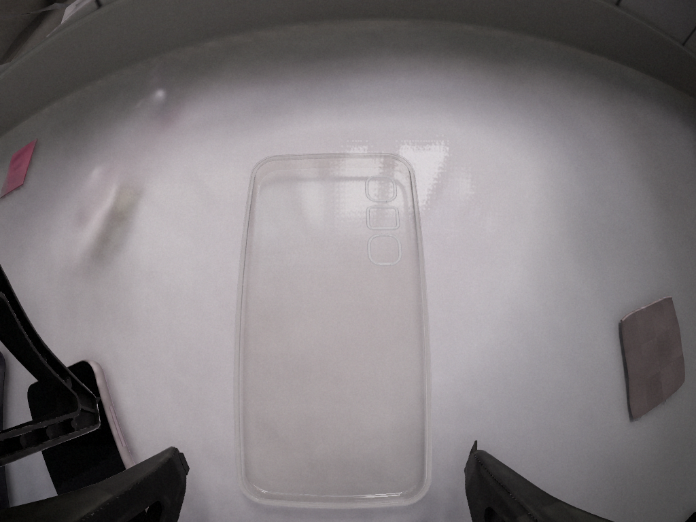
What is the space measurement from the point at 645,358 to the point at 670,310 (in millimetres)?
45

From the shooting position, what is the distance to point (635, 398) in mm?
108

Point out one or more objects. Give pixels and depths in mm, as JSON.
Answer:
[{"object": "clear phone case", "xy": [300, 321], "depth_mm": 125}, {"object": "pink card", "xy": [18, 163], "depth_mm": 160}]

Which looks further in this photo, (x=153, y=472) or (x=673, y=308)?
(x=673, y=308)

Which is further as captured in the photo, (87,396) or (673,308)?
(673,308)

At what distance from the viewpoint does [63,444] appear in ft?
0.31

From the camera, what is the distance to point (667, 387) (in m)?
0.11

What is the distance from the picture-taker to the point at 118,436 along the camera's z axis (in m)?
0.10

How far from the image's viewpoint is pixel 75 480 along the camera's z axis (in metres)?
0.09

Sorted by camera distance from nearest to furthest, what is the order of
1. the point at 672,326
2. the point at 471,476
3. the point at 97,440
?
the point at 471,476
the point at 97,440
the point at 672,326

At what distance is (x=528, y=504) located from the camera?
4.7 centimetres

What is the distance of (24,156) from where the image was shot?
0.16 meters

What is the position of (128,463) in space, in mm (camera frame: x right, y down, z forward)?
(-100, 92, 99)

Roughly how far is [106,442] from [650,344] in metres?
0.29

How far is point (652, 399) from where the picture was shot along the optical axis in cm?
10.7

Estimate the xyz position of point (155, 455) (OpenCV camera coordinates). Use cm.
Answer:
(-5.8, 5.9, 7.0)

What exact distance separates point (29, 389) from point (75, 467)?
5.4 centimetres
